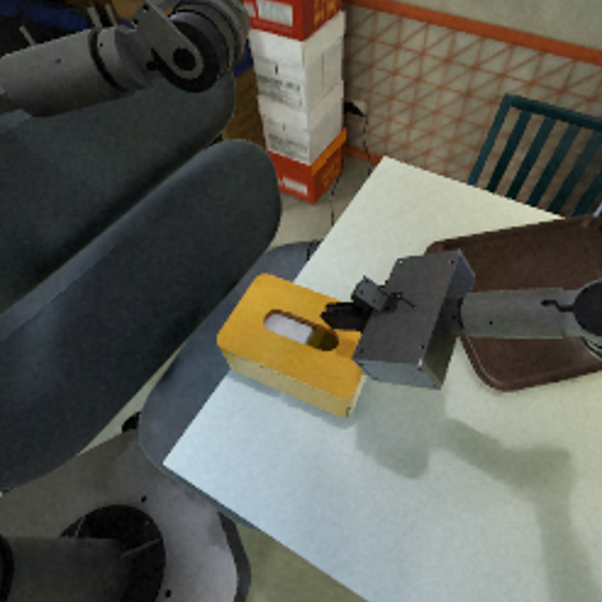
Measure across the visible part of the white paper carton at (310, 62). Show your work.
Real span ≈ 33.4 cm
Endpoints: (256, 73), (340, 57)
Span in the image = √((340 - 256)² + (73 - 57)²) = 86 px
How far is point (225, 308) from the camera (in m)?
0.99
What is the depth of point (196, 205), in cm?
76.6
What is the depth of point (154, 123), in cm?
66.0
